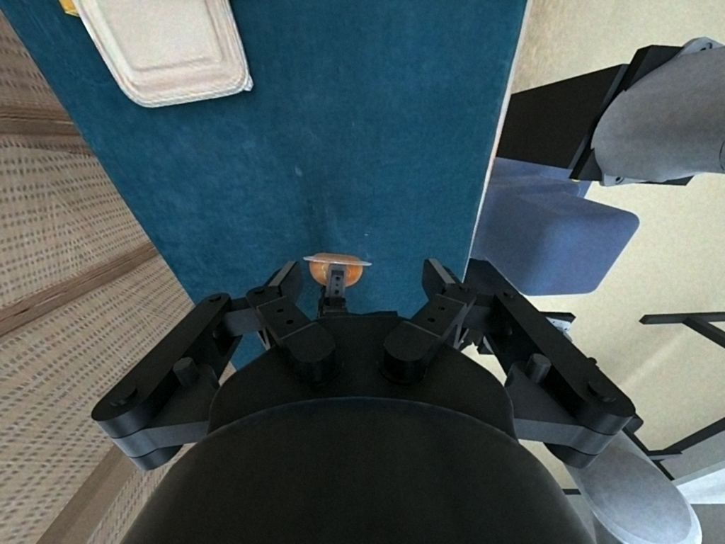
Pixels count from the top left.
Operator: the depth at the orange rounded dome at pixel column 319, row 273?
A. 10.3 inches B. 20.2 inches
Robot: A
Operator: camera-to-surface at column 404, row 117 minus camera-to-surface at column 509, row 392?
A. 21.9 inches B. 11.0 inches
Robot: B
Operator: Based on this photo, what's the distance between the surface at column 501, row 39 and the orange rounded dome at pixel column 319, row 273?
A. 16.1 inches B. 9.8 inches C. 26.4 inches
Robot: A
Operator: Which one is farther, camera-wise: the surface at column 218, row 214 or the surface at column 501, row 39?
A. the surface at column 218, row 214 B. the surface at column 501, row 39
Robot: A
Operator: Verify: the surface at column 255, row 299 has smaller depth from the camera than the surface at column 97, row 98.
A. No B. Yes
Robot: B
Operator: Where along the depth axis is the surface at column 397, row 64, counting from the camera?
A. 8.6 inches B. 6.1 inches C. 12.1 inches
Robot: C
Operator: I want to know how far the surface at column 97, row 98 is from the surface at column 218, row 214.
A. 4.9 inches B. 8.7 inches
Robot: B
